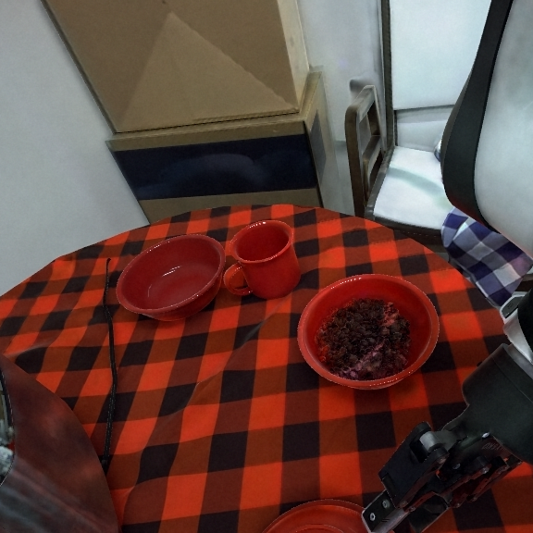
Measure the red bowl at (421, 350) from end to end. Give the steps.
Actual span ≈ 16.0 cm
Edge pixels: (297, 331), (438, 331)
Apparent span = 438 - 297 = 141 px
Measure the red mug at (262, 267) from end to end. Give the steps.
Actual span ≈ 11.2 cm
Edge pixels: (262, 221), (262, 297)
Apparent span = 297 - 221 = 76 px
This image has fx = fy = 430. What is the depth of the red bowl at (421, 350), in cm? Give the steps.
Distance = focal length · actual span / apparent span = 430 · 16.0 / 141 = 48.8 cm
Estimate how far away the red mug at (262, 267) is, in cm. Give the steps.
Distance = focal length · actual span / apparent span = 430 · 11.2 / 76 = 63.4 cm
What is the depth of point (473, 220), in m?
0.909
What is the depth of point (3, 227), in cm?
88.1
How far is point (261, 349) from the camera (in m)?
0.559
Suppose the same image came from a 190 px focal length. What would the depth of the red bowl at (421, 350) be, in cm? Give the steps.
Distance = focal length · actual span / apparent span = 190 · 16.0 / 141 = 21.6 cm
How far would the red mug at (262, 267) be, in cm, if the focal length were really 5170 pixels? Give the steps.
Distance = focal length · actual span / apparent span = 5170 · 11.2 / 76 = 761.9 cm
